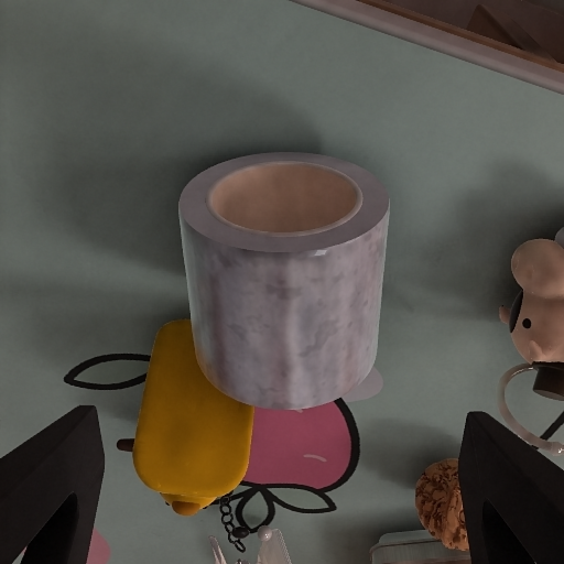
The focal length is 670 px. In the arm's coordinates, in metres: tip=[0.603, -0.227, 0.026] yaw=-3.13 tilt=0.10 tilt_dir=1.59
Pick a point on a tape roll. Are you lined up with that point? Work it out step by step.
Tape roll: at (290, 339)
Spot straight below the gripper: (283, 338)
Error right in the picture ≈ 0.002 m
Error up in the picture ≈ 0.000 m
Picture right, in the arm's axes = (cos(yaw), sin(yaw)) = (cos(-3.13), sin(-3.13)) = (-1.000, -0.012)
Picture up, in the arm's axes = (-sin(yaw), cos(yaw)) = (0.012, -1.000)
Move = error right × picture right + error up × picture up = 0.002 × (-1.000, -0.012) + 0.000 × (0.012, -1.000) = (-0.002, 0.000) m
New position = tip + move = (0.603, -0.227) + (-0.002, 0.000) = (0.601, -0.227) m
Distance to move = √((-0.002)² + 0.000²) = 0.002 m
Lined up (within 0.02 m)? 0.002 < 0.02, so yes
